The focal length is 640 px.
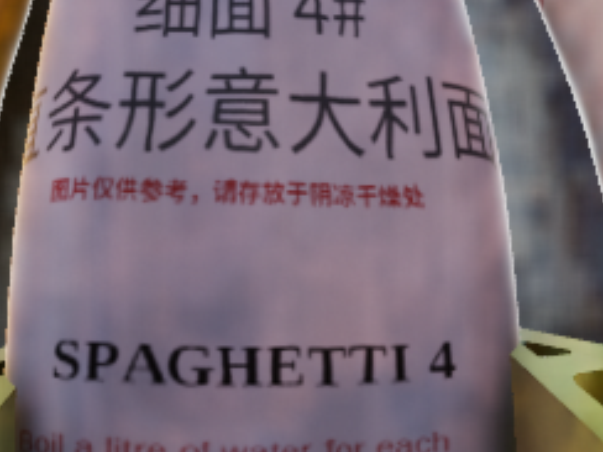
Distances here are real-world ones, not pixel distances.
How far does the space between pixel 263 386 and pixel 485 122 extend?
0.167 feet

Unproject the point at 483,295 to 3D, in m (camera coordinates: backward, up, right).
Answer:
(-0.082, -0.009, 0.024)

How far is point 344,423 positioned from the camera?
0.07m

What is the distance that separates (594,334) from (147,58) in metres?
0.09

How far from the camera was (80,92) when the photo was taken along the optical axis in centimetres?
8.3

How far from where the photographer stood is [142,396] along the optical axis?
0.07 metres

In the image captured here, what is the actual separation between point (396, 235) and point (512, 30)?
68mm

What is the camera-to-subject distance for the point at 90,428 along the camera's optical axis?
6.8cm

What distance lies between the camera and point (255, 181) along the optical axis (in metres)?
0.08

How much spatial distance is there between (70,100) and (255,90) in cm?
2.6

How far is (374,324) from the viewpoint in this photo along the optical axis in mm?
78

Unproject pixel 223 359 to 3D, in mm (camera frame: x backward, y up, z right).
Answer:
(-74, -16, -9)

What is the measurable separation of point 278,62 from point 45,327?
47 mm

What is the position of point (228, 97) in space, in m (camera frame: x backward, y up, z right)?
(-0.085, 0.017, -0.010)

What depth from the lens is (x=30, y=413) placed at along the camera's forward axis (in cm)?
7.0

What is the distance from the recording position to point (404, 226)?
0.271 ft

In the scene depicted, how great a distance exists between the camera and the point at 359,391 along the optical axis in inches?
2.97

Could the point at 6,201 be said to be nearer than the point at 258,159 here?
No

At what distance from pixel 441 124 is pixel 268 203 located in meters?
0.03
